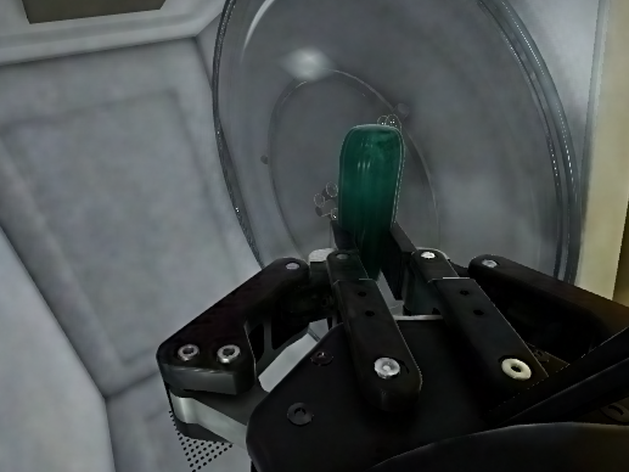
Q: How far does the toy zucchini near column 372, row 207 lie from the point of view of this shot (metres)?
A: 0.144 m
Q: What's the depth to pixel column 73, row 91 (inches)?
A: 10.8 in
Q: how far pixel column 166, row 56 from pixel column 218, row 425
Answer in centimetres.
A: 32.7 cm
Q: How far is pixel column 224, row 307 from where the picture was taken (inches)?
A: 3.8 in
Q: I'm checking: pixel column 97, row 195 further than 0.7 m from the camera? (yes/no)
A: no
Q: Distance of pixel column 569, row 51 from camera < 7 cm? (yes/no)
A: no
